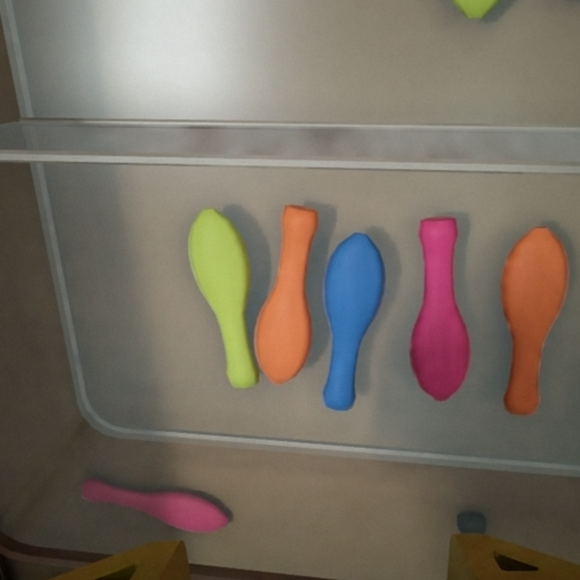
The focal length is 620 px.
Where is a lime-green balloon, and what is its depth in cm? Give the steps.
Position in the image: (227, 259)
Endpoints: (206, 208), (250, 386)
Size in pixels = √((250 - 206)² + (386 - 208)²) = 183 px
Physical size ≈ 4.8 cm
Distance = focal length × physical size / size in pixels = 620 × 4.8 / 183 = 16.3 cm
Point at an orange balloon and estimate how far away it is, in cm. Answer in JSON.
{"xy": [540, 281], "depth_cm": 14.3}
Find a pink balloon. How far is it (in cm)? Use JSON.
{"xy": [448, 330], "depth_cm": 15.2}
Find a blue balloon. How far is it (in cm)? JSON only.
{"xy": [358, 273], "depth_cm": 14.8}
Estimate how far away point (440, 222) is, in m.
0.140
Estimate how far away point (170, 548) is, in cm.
8.6
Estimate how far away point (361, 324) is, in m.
0.154
